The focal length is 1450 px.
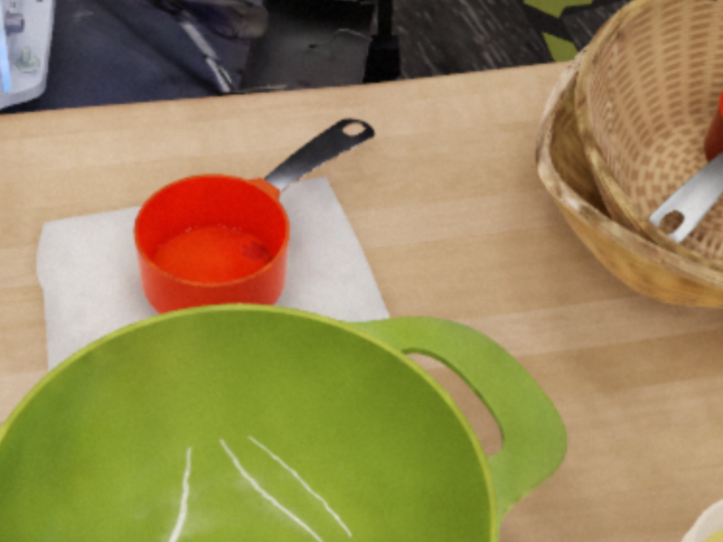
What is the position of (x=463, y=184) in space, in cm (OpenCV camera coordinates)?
(5.3, -4.5, 75.7)

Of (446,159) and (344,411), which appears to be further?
(446,159)

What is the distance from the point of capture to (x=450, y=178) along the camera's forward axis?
0.76 metres

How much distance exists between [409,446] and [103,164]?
26.2cm

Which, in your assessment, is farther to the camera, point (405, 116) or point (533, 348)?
point (405, 116)

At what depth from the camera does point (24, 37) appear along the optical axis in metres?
1.04

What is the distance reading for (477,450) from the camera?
1.757 ft

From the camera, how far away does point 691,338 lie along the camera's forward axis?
694mm

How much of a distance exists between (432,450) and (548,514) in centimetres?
8.1

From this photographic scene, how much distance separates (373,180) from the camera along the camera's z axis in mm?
756

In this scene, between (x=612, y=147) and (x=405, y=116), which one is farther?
(x=405, y=116)

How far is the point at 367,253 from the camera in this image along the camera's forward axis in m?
0.72

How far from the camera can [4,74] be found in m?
0.99

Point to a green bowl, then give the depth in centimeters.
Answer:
(114, 510), 59.0 centimeters

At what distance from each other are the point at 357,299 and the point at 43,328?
0.488 ft

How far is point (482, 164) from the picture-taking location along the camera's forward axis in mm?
768

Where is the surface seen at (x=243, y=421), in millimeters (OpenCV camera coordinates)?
(-49, 63, 607)

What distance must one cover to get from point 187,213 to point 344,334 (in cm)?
16.5

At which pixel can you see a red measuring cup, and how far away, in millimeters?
[232,236], 715 millimeters
